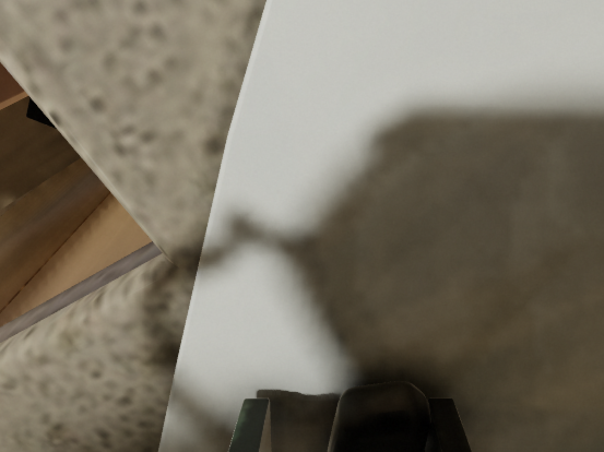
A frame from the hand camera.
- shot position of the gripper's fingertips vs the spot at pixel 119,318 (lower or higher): lower
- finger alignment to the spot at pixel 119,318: left: 6.5 cm and up: 2.8 cm
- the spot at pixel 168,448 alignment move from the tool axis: left: 5.4 cm and down: 1.4 cm
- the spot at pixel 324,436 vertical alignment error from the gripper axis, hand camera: down: 0.9 cm
